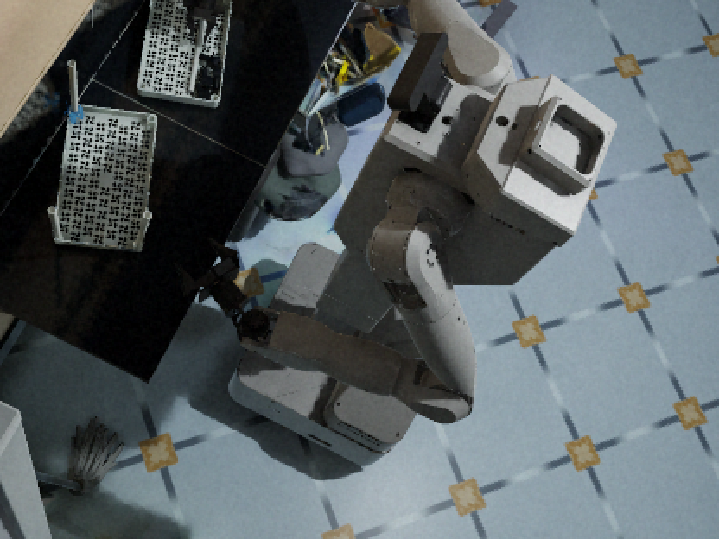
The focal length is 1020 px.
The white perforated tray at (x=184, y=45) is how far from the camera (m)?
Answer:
The range from the camera to the white perforated tray at (x=184, y=45) is 2.53 meters.
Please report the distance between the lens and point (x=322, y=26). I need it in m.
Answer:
The distance from the camera to point (x=322, y=26) is 2.66 meters.
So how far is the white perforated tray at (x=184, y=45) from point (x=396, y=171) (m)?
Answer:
Taking depth into account, the white perforated tray at (x=184, y=45) and point (x=396, y=171) are 0.88 meters apart.
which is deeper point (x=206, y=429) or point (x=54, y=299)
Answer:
Of the pair point (x=206, y=429) and point (x=54, y=299), the one farther out is point (x=206, y=429).
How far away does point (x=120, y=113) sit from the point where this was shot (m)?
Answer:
The scene depth at point (x=120, y=113) is 2.36 meters.
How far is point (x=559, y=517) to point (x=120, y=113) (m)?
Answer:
The estimated distance from point (x=120, y=113) to point (x=559, y=517) is 1.84 meters.
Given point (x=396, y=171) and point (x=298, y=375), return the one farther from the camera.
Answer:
For point (x=396, y=171) versus point (x=298, y=375), the deeper object is point (x=298, y=375).
